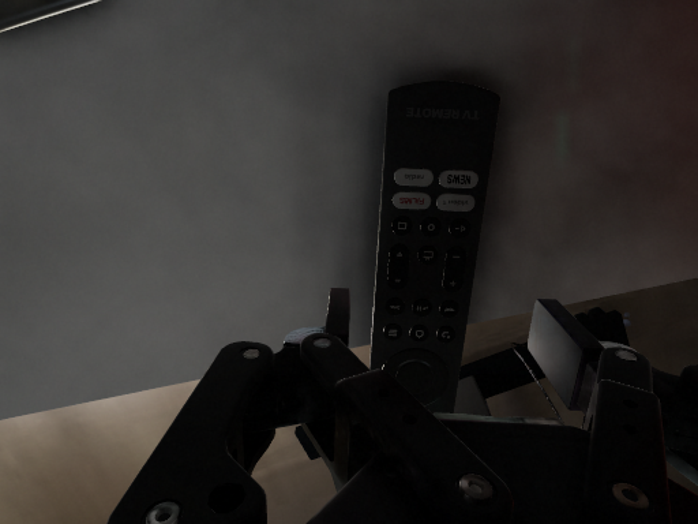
Estimate the real-world distance between the spot at 172,224 and the black remote control at 432,265. Use meters.
Around 0.108 metres

Estimate how far from the lens the black remote control at 432,265 is. Use meters.
Around 0.170 metres

How do the spot at 671,101 and the spot at 524,456 compare, which is closer to the camera?
The spot at 524,456

Okay, the spot at 128,523 versus the spot at 192,209: which one's closer to the camera?
The spot at 128,523

In this image, which is closer: the spot at 172,224 or the spot at 262,504?
The spot at 262,504

What distance separates the spot at 671,101 from the spot at 366,107 (meters)?
Around 0.113 metres

